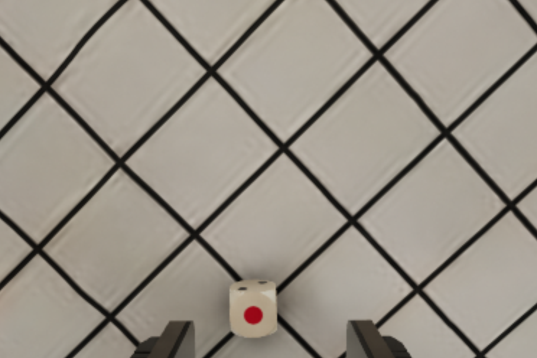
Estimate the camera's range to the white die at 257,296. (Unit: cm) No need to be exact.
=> approx. 18 cm
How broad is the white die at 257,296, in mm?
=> approx. 17 mm
